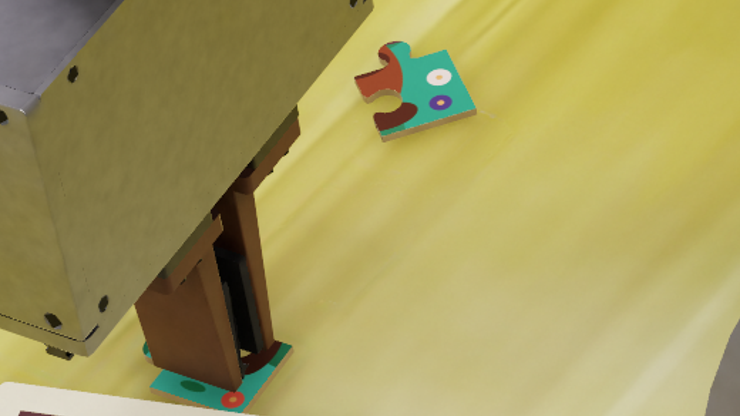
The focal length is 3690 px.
checking depth order, pixel (168, 121) or pixel (417, 93) nearer the camera? Tell me briefly. -> The closer one is pixel (168, 121).
What is the distance between the camera and pixel (175, 268)? Tell me briefly. -> Its depth is about 944mm.
Roughly how far is pixel (417, 93) from pixel (168, 121) in the actual scene? Tell me briefly. -> Estimated: 187mm.
what is distance between pixel (185, 114) and pixel (50, 299)
Tell me briefly. -> Approximately 59mm.
Please tell me the depth of pixel (50, 299) as seen from the camera. Tell me briefly. -> Pixel (50, 299) sits about 903mm away.
Give me the range from the camera to pixel (251, 269). Tell me briefly. -> I'd say 991mm.
